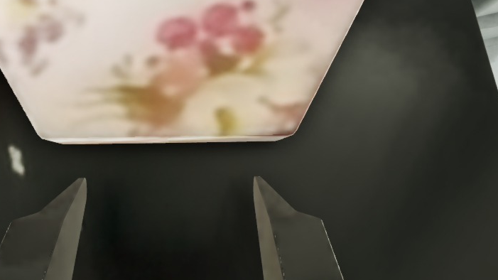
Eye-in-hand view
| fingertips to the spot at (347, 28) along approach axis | 3.0 centimetres |
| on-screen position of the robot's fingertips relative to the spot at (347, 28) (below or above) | below |
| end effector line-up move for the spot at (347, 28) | right by 5.6 centimetres, then up by 3.8 centimetres |
